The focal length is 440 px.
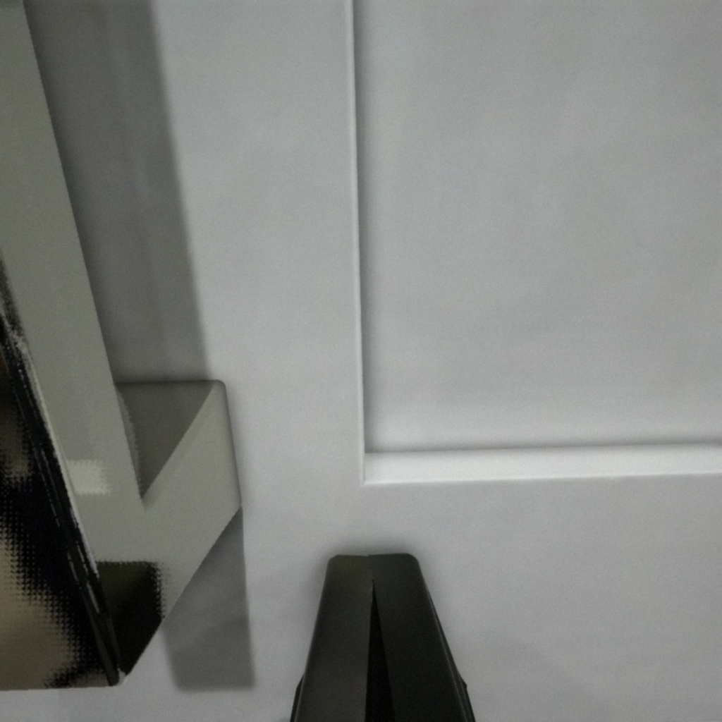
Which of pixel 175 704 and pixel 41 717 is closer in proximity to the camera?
pixel 175 704

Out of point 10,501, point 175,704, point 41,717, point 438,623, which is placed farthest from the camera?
point 41,717

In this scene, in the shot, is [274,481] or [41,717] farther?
[41,717]

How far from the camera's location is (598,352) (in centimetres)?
6.5

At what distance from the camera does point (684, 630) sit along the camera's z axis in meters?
0.074

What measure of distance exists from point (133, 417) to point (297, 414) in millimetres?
20

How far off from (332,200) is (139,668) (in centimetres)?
8.3

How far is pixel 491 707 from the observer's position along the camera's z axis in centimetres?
8.0

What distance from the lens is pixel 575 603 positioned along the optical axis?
7.2 centimetres

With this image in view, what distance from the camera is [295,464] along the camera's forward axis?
0.062m

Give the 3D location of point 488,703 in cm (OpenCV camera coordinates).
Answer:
(2.3, 6.3, 8.0)

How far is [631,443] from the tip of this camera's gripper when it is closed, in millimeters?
50

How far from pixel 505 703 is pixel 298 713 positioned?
0.191 ft

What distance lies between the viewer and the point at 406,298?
0.203 feet

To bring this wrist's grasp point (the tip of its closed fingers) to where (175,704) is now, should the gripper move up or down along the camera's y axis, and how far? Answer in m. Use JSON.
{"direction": "down", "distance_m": 0.022}

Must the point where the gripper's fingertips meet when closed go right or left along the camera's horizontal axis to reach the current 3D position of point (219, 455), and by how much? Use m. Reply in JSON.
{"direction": "left", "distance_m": 0.020}

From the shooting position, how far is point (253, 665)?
7.5 cm

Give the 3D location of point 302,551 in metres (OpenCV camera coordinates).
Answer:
(-0.009, 0.029, 0.067)

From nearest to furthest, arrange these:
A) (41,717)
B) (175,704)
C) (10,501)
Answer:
(10,501) → (175,704) → (41,717)

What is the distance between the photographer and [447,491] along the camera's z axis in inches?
2.51

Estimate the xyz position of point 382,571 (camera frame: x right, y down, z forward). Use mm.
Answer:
(3, 29, 60)

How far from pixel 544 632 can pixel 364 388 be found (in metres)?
0.052

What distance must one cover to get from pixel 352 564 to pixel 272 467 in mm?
18

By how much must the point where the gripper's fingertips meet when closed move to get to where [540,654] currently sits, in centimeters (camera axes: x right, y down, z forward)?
(2.9, 1.2, 0.7)

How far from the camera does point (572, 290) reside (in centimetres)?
6.2

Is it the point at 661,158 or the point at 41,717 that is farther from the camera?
the point at 41,717

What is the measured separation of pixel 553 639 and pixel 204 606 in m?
0.059
